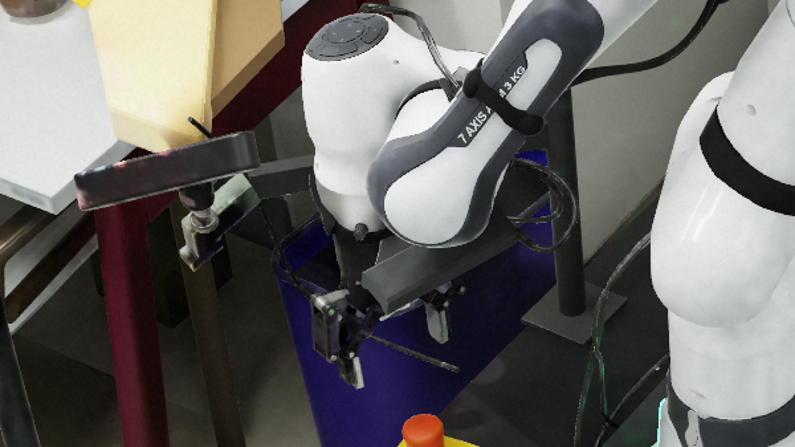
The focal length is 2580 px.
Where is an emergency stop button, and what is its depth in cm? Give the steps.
Location: (431, 435)
Opposite edges: (405, 444), (443, 435)
Apparent size = √((443 - 405)² + (444 - 435)²) = 39 px
Actual size ≈ 3.5 cm
Distance from the camera = focal length · actual size / apparent size = 2580 · 3.5 / 39 = 231.5 cm
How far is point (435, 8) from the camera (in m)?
3.499
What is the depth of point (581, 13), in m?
1.875
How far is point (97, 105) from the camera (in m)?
3.101
